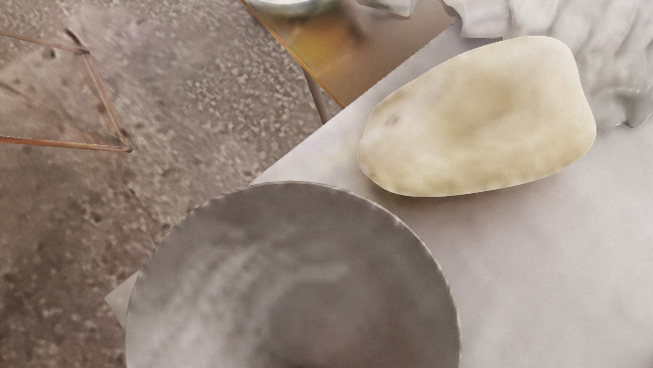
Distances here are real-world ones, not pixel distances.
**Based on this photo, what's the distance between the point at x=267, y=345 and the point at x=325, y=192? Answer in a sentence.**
The distance of the point at x=267, y=345 from the point at x=325, y=192 is about 12.4 centimetres.

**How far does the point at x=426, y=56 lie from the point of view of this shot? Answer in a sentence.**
The point at x=426, y=56 has a depth from the camera of 32.4 centimetres.

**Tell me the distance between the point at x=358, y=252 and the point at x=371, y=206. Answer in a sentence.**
The distance of the point at x=358, y=252 from the point at x=371, y=206 is about 4.6 centimetres.

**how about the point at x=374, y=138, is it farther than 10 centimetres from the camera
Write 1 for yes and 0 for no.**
1

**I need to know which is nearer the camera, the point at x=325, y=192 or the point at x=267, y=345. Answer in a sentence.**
Depth-wise, of the point at x=325, y=192 and the point at x=267, y=345, the nearer is the point at x=325, y=192.

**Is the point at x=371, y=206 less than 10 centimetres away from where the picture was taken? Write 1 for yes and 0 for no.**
0

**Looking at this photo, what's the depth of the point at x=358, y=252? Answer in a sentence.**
The distance from the camera to the point at x=358, y=252 is 24.5 centimetres.

